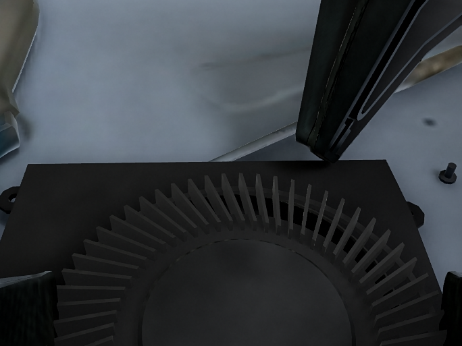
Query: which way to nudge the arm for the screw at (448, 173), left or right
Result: Easy: right.
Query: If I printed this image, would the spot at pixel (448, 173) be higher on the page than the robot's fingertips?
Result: Yes.
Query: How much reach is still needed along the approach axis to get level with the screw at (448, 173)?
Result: 6 centimetres from the fingertips.
